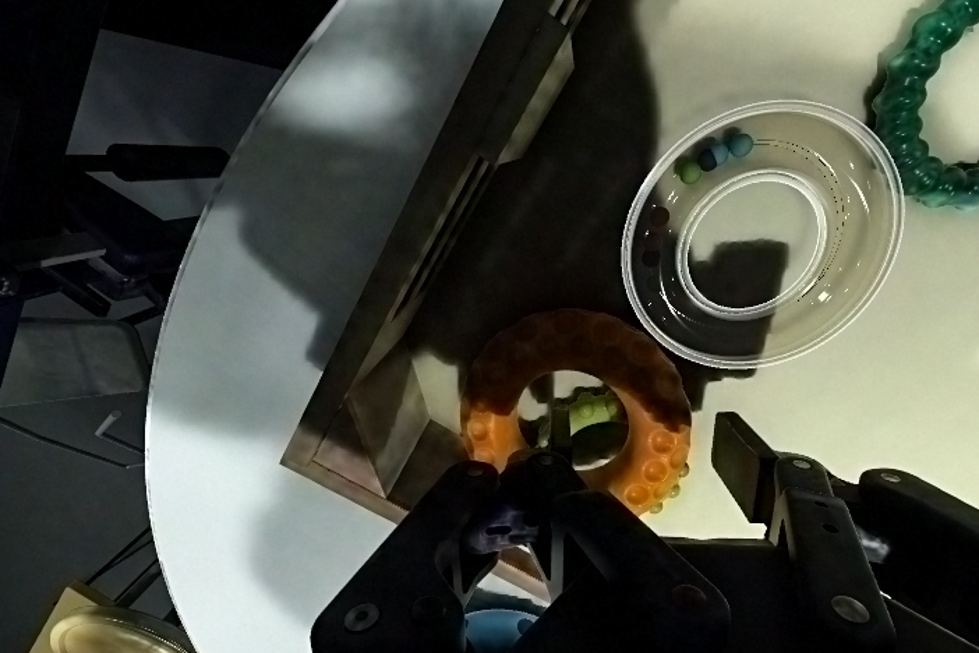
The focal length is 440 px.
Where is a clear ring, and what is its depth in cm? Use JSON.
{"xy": [850, 230], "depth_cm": 13.2}
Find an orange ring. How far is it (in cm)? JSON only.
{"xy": [635, 352], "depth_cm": 15.1}
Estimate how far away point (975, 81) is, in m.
0.129
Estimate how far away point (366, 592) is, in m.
0.077
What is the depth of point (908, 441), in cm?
18.4
